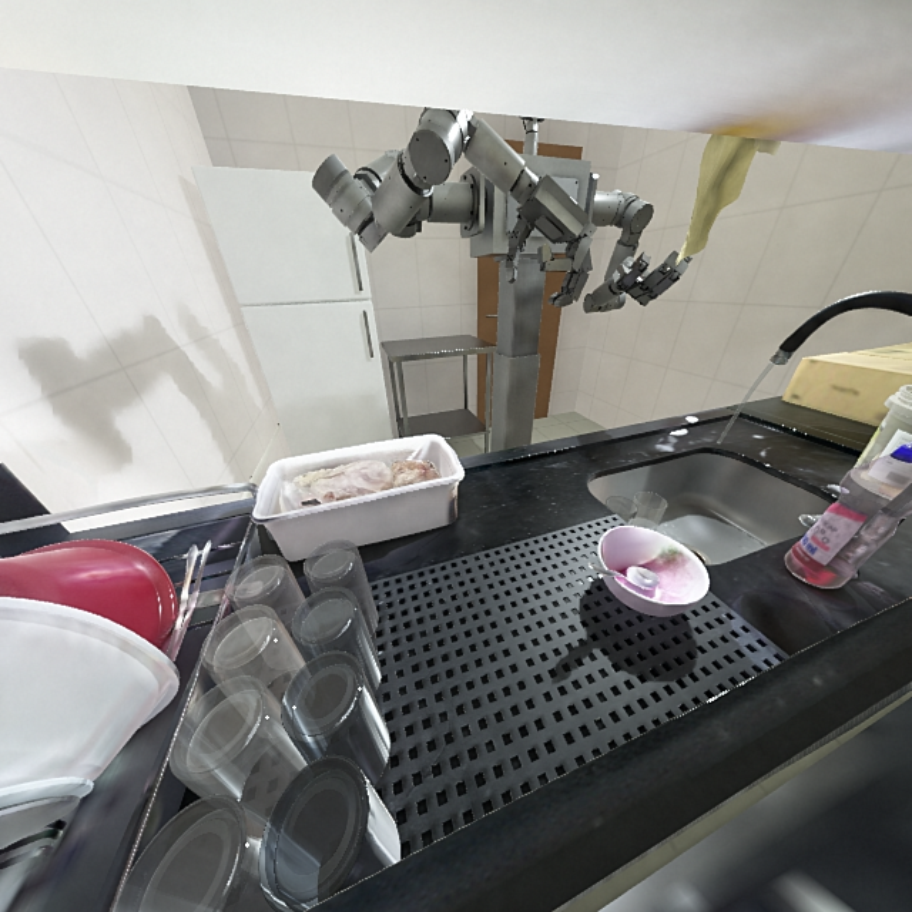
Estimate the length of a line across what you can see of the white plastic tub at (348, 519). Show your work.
Actual size ≈ 32.4 cm
Edge pixels: (252, 518), (463, 470)
Apparent size = √((463 - 252)² + (518 - 470)²) = 216 px
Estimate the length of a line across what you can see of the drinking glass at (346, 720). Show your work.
Actual size ≈ 7.4 cm
Edge pixels: (292, 742), (378, 707)
Apparent size = √((378 - 292)² + (742 - 707)²) = 93 px
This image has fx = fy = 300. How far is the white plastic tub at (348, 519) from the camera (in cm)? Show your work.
Depth = focal length · actual size / apparent size = 300 · 32.4 / 216 = 45.0 cm
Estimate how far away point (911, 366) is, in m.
0.81
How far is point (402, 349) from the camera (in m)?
2.06
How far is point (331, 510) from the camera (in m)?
0.46
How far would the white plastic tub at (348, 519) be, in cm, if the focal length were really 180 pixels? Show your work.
Depth = focal length · actual size / apparent size = 180 · 32.4 / 216 = 27.0 cm
